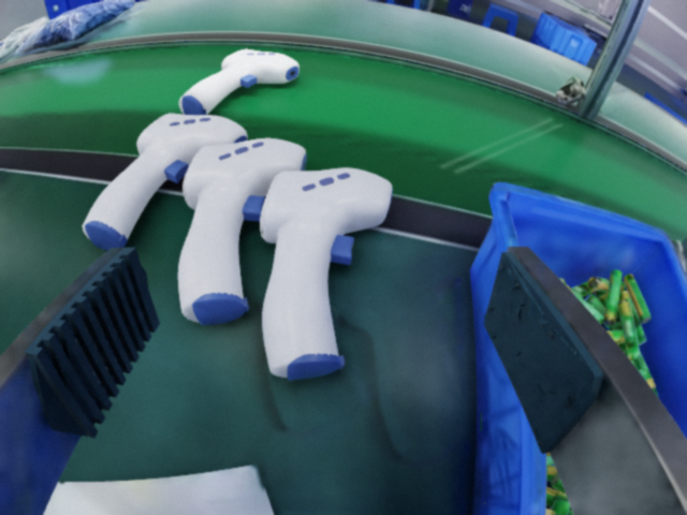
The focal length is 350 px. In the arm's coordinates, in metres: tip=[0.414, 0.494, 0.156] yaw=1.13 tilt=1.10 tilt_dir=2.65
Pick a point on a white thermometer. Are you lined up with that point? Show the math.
White thermometer: at (117, 203)
Where the gripper would land if lowered straight down: (309, 397)
Offset right in the picture ~ -0.148 m
Offset up in the picture ~ 0.113 m
Picture right, in the arm's axes = (cos(yaw), sin(yaw)) = (cos(1.13), sin(1.13)) = (0.427, 0.904)
Picture up, in the arm's axes = (-sin(yaw), cos(yaw)) = (-0.904, 0.427)
Move = offset right * picture right + offset up * picture up = -0.148 * (0.427, 0.904) + 0.113 * (-0.904, 0.427) = (-0.165, -0.086) m
New position = tip + move = (0.414, 0.494) + (-0.165, -0.086) = (0.249, 0.408) m
Distance to move = sqrt((-0.165)**2 + (-0.086)**2) = 0.186 m
Lined up (within 0.02 m)? 0.186 >= 0.02, so no
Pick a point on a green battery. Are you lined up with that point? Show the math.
Green battery: at (630, 283)
Where the gripper would land if lowered straight down: (309, 397)
Offset right in the picture ~ 0.248 m
Offset up in the picture ~ 0.062 m
Picture right, in the arm's axes = (cos(yaw), sin(yaw)) = (cos(1.13), sin(1.13)) = (0.427, 0.904)
Picture up, in the arm's axes = (-sin(yaw), cos(yaw)) = (-0.904, 0.427)
Move = offset right * picture right + offset up * picture up = 0.248 * (0.427, 0.904) + 0.062 * (-0.904, 0.427) = (0.050, 0.251) m
New position = tip + move = (0.414, 0.494) + (0.050, 0.251) = (0.464, 0.745) m
Distance to move = sqrt(0.050**2 + 0.251**2) = 0.256 m
Lined up (within 0.02 m)? 0.256 >= 0.02, so no
